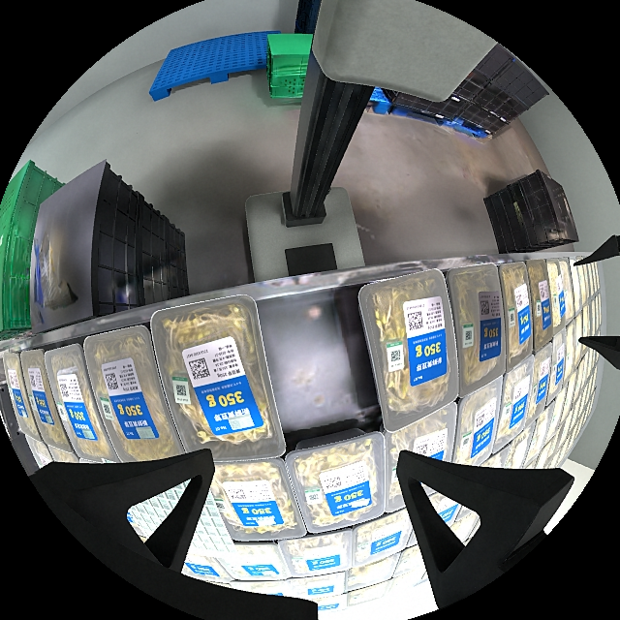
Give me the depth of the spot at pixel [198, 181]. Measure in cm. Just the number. 101.2
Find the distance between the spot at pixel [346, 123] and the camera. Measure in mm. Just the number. 342
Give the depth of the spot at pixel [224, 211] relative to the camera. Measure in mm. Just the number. 1033
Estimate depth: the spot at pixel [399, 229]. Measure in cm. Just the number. 116.0
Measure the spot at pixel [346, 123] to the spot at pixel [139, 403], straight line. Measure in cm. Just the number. 57.2
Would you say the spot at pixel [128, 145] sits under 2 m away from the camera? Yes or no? Yes.
